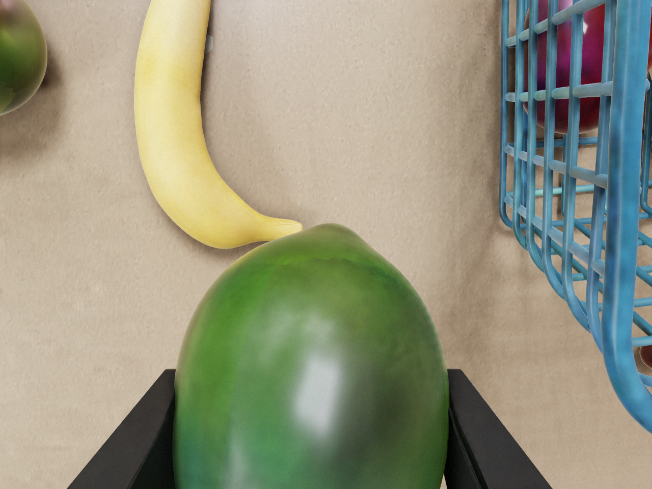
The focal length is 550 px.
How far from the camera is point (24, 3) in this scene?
0.816 ft

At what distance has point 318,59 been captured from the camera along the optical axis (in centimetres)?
30.8

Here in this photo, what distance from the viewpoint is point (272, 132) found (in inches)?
12.28

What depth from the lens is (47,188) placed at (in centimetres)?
29.8

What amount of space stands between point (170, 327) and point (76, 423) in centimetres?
8.2

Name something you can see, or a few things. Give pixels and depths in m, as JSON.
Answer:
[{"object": "blue basket", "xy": [626, 23], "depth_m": 0.151}, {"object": "yellow banana", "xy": [179, 171], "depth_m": 0.271}]

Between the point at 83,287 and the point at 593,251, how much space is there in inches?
10.36

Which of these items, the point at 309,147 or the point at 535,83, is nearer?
the point at 535,83

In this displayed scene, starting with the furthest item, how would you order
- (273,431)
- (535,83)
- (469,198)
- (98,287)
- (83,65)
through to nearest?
(469,198)
(98,287)
(83,65)
(535,83)
(273,431)

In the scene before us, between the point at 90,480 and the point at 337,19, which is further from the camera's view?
the point at 337,19

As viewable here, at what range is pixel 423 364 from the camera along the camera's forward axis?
0.102 meters

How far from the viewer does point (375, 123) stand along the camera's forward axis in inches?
12.64

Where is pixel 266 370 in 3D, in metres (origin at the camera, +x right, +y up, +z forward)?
(-0.010, -0.022, 0.093)

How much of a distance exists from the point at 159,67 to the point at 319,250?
0.631ft

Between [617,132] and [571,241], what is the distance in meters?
0.072

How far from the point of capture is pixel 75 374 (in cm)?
32.2

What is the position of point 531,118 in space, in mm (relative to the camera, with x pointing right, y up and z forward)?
(99, 61, 264)

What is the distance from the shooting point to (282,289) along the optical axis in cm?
10.1
